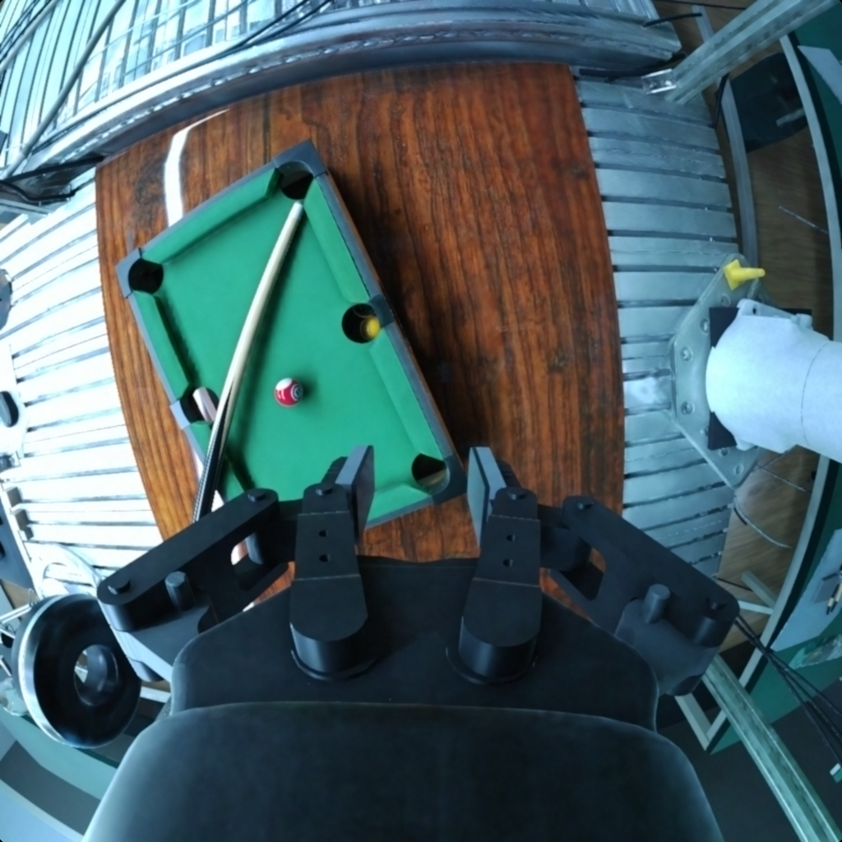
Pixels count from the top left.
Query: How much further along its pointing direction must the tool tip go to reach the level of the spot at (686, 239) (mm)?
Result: approximately 288 millimeters
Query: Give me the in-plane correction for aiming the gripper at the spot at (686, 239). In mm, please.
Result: 306 millimeters right / 157 millimeters up
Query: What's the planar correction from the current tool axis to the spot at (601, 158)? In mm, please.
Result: 196 millimeters right / 237 millimeters up
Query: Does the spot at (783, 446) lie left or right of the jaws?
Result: right
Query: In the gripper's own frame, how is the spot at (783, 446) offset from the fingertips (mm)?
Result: 389 millimeters right / 56 millimeters down / 164 millimeters forward
